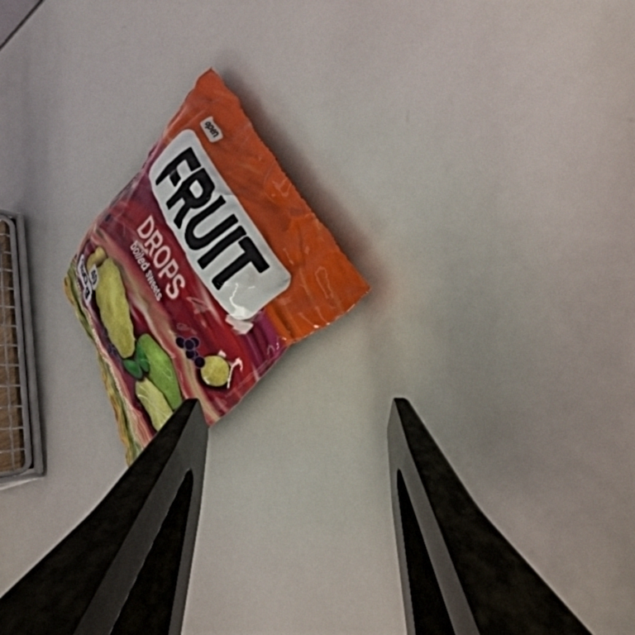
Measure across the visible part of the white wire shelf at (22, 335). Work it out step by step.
True size ≈ 19.3 cm
Opposite edges: (22, 214), (22, 483)
Size in the image = 483 - 214 = 269 px
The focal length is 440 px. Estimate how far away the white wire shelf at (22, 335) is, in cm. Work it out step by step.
Distance = focal length × true size / size in the image = 440 × 19.3 / 269 = 31.6 cm
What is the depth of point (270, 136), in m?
0.19
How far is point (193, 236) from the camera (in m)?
0.17
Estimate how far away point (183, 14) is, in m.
0.24
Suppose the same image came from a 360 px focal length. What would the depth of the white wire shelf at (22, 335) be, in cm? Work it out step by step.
Distance = focal length × true size / size in the image = 360 × 19.3 / 269 = 25.8 cm
